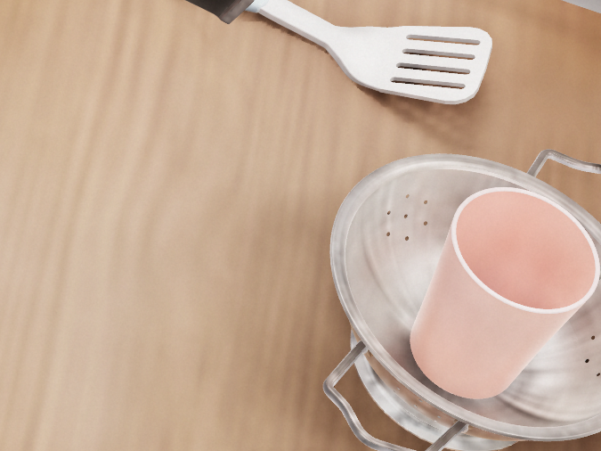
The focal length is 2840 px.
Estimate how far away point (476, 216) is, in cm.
79.5
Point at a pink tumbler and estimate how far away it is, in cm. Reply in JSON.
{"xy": [537, 282], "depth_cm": 80.5}
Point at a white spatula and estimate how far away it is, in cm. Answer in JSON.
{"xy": [379, 61], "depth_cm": 88.5}
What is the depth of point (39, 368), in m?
0.774
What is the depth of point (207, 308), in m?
0.804
